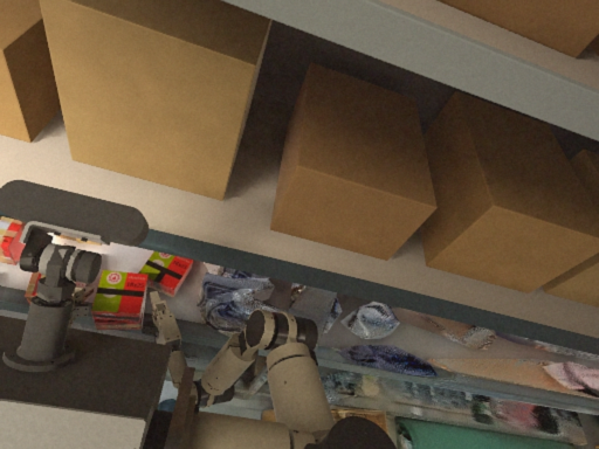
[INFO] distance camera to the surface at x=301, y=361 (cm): 69.4
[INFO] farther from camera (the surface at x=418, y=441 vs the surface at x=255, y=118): surface at x=418, y=441
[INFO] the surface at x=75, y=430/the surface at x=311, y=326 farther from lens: surface at x=311, y=326
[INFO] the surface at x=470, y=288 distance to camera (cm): 89.0
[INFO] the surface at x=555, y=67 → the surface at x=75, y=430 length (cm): 65.3
